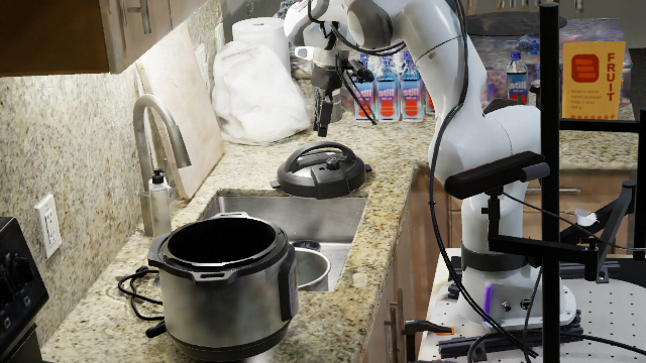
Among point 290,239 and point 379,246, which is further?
point 290,239

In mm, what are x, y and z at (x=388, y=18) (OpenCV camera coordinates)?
(120, -301, 1992)

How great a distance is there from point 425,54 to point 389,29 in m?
0.110

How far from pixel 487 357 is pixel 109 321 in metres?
0.739

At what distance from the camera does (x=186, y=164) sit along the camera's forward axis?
88.44 inches

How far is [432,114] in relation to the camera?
3124mm

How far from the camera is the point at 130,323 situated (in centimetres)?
211.5

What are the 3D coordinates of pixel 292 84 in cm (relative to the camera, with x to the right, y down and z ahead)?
(-8.4, -26.6, 294.6)

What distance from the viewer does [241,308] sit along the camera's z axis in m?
1.898

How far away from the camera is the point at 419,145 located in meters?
2.901

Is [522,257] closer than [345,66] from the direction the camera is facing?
Yes

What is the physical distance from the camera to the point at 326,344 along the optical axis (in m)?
1.991

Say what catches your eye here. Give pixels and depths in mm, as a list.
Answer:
- burner knob (22,268): 1725 mm
- white plastic bag (257,89): 2913 mm
- pressure cooker lid (315,183): 2599 mm
- rice cooker (211,309): 1892 mm

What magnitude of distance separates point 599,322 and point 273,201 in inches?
37.07

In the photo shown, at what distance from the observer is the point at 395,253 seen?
2.588 metres

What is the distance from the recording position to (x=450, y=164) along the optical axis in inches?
72.99

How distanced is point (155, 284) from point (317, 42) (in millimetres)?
644

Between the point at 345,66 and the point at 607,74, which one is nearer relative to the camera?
the point at 345,66
